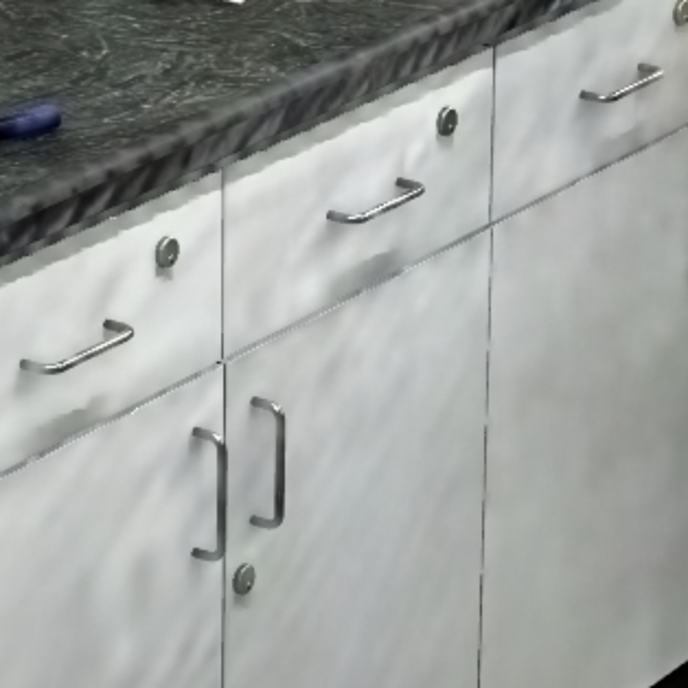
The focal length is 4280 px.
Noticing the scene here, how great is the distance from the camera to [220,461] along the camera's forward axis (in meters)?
3.291

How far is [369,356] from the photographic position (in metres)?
3.500

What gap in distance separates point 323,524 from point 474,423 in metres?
0.235

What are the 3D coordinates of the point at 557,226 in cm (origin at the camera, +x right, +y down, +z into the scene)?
(18.6, -10.2, 372.6)

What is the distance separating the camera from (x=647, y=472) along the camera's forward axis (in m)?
3.973

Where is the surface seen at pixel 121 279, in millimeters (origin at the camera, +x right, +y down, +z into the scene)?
(-165, -48, 3177)

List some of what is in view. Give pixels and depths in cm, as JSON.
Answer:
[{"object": "base cabinet door", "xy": [391, 678], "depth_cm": 364.5}]

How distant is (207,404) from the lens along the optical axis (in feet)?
10.852

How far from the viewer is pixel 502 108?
3.605m

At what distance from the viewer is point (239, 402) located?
131.77 inches

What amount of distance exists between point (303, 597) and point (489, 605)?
319mm

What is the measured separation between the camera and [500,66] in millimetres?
3587

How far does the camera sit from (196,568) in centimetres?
334.4
